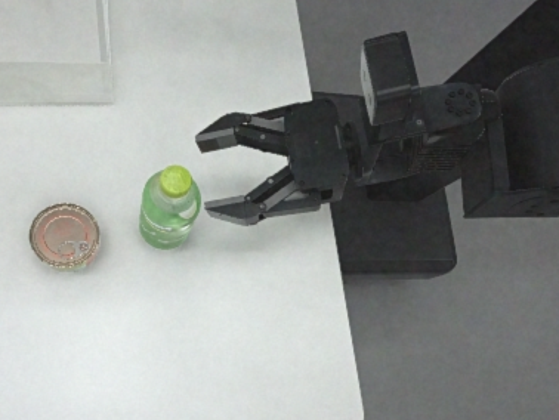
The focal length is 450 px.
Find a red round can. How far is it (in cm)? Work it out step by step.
Location: (62, 249)
Edges: (29, 237), (100, 237)
Span in the image = 100 - 29 = 71 px
Physical span ≈ 7.6 cm
Depth = focal length · physical span / span in the image = 450 · 7.6 / 71 = 48.2 cm
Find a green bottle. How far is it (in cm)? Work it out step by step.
Location: (161, 219)
Edges: (141, 204), (195, 219)
Span in the image = √((195 - 141)² + (219 - 204)²) = 56 px
Physical span ≈ 5.7 cm
Depth = focal length · physical span / span in the image = 450 · 5.7 / 56 = 45.8 cm
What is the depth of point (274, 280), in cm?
58.7
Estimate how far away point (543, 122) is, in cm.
36.2
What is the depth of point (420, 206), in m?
1.357
